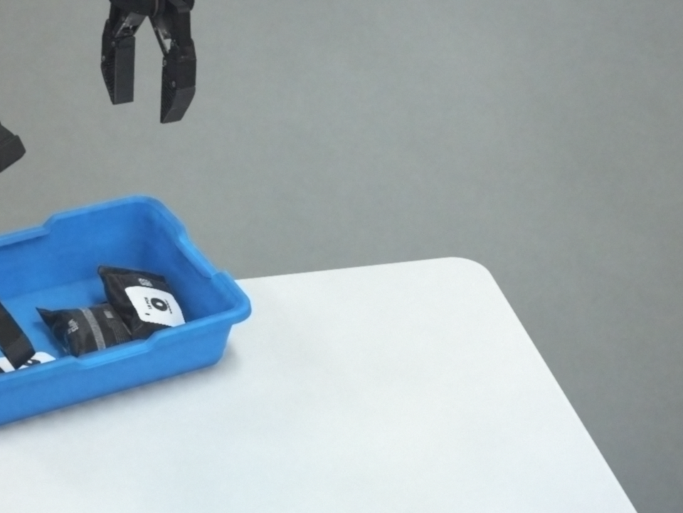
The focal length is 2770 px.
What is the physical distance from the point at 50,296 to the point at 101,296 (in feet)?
0.17

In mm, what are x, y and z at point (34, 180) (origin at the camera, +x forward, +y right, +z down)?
(4473, -496, -122)

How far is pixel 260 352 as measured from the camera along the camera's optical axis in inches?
111.91

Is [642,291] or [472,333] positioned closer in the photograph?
[472,333]

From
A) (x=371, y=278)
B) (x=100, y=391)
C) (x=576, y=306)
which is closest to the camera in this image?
(x=100, y=391)

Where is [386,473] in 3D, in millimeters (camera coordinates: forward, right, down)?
(2695, 44, 211)

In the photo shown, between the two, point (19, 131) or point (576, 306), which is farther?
point (19, 131)

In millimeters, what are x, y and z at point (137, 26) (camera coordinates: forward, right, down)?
(2868, -211, -238)

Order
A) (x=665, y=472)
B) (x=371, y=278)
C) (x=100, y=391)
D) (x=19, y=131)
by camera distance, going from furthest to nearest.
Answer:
(x=19, y=131) → (x=665, y=472) → (x=371, y=278) → (x=100, y=391)

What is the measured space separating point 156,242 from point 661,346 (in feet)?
4.88

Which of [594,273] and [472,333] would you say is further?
[594,273]

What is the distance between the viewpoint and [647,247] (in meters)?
4.45

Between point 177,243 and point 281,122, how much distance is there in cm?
181.9

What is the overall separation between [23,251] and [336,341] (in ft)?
1.10

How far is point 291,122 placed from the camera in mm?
4679

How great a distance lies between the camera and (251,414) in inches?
108.51

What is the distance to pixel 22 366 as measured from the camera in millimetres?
2721

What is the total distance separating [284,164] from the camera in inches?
179.87

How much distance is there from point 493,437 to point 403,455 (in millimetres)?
99

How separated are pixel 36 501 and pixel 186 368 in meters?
0.24

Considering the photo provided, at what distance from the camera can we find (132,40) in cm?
287.6

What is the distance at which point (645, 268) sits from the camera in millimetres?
4397

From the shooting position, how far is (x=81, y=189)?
14.642 feet
